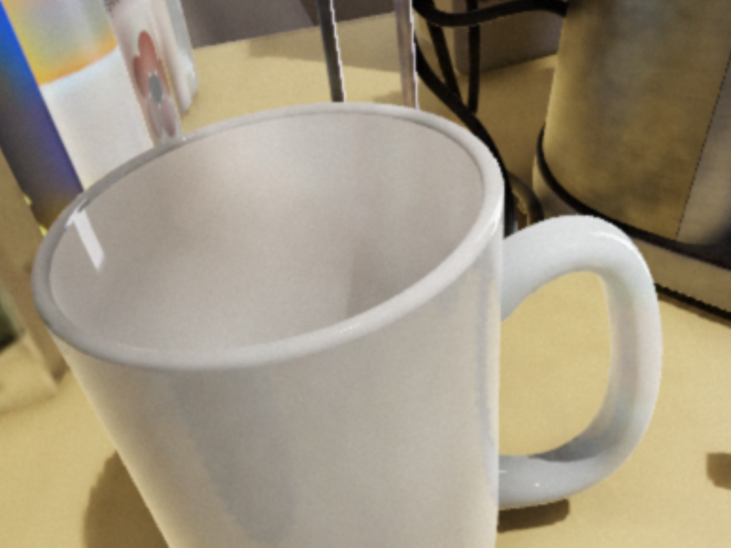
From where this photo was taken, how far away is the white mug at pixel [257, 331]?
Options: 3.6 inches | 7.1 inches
7.1 inches

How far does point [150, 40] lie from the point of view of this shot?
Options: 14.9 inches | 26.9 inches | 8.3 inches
14.9 inches

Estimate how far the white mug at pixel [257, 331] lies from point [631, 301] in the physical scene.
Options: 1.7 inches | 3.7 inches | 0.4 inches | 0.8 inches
3.7 inches

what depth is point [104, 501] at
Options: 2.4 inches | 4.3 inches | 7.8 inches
7.8 inches

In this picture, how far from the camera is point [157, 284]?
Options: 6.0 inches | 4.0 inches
6.0 inches

